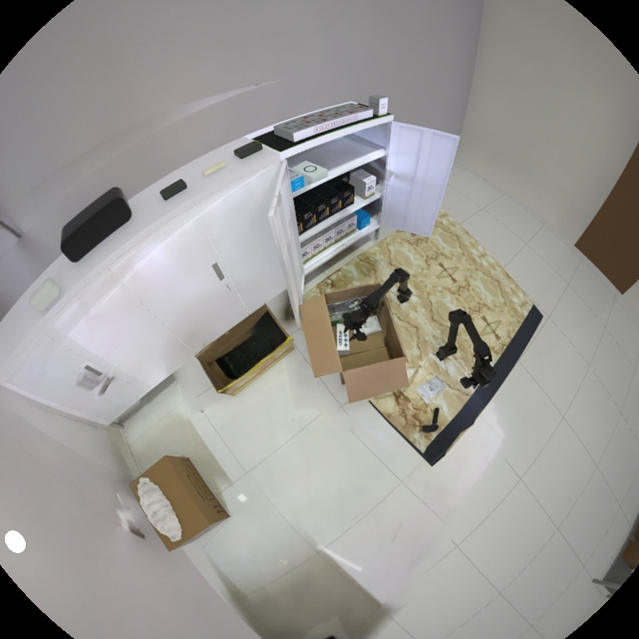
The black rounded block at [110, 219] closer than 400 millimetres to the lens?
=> nope
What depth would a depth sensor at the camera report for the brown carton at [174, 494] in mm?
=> about 1066 millimetres
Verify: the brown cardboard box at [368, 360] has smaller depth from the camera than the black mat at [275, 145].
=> nope
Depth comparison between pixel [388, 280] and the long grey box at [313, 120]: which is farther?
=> pixel [388, 280]
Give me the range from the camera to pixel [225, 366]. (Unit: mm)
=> about 1556 millimetres
